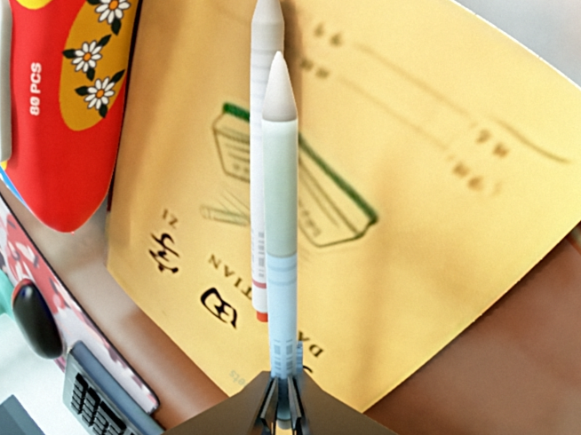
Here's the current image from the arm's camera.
The separation between the fingertips and the black mouse at [38, 317] measures 36 centimetres.
The separation between the fingertips and the keypad at [109, 423] measures 33 centimetres.
